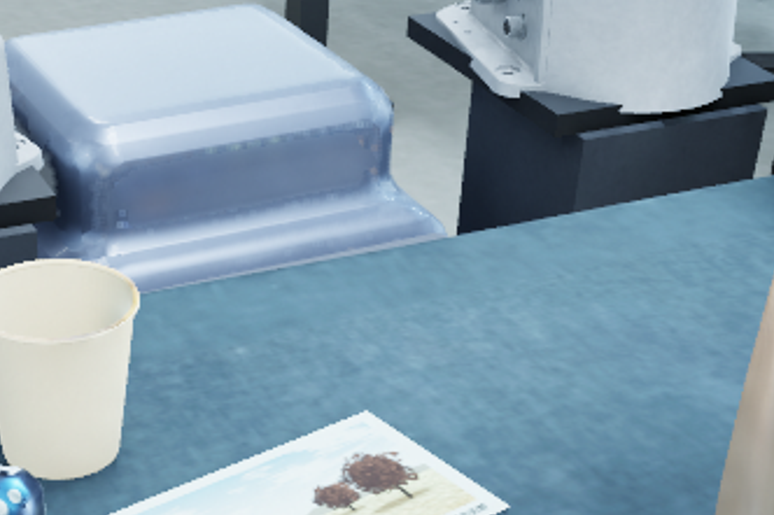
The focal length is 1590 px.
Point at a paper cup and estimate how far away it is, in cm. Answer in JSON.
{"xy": [54, 385], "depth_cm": 65.9}
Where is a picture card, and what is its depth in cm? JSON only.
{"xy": [355, 478], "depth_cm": 68.9}
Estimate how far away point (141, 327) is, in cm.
80.5
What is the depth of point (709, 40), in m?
1.011
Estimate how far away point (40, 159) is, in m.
0.948
